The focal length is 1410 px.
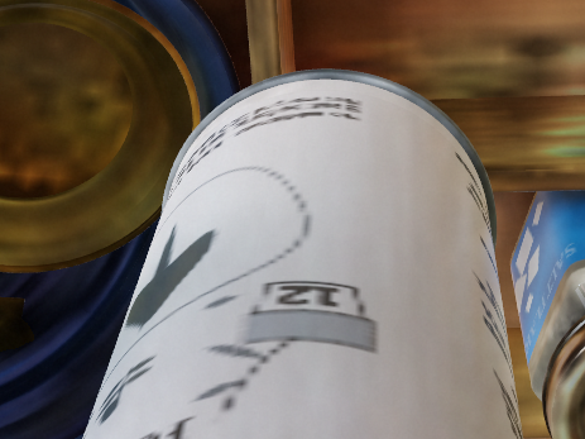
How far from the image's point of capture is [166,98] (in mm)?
302

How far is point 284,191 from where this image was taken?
0.537 ft

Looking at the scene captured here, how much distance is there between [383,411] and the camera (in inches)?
4.86

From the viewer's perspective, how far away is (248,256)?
150mm

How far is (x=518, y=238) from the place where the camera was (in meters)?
0.339

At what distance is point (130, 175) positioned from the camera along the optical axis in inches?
12.38

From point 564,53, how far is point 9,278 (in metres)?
0.137

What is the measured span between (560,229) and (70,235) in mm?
108

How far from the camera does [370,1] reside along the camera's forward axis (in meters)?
0.318

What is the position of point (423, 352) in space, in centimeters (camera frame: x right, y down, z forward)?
(1.3, 1.3, 13.6)

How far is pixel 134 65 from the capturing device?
301 mm

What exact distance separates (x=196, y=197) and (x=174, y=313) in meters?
0.032

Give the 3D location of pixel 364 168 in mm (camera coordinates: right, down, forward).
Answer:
(9, -6, 171)

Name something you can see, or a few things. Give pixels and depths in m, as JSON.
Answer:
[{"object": "amber brown disc", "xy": [4, 134], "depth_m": 0.303}]

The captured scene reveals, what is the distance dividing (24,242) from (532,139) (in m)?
0.113
